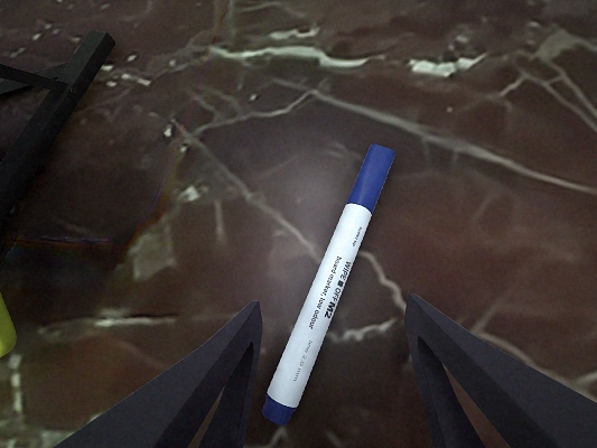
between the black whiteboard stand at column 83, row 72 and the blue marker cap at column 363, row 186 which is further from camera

Probably the black whiteboard stand.

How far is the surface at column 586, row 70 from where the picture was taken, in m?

I'd estimate 0.180 meters.

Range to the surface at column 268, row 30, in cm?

I'd estimate 21.6 centimeters.

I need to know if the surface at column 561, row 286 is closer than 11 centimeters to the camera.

No.

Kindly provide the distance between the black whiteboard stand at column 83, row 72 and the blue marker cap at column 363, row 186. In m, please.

The distance is about 0.207 meters.

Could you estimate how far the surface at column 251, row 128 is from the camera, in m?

The depth is 0.191 meters.

